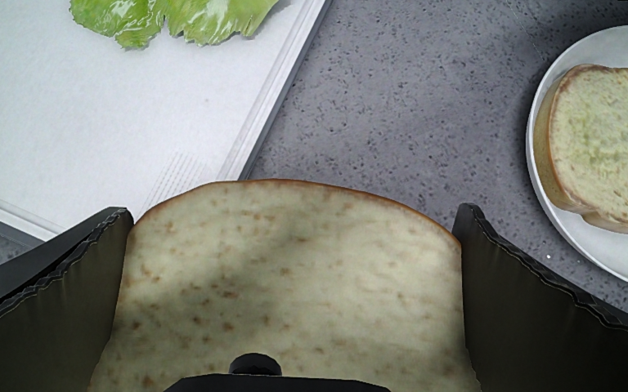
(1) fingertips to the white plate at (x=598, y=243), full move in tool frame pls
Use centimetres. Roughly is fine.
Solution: 19 cm right, 9 cm down, 14 cm forward
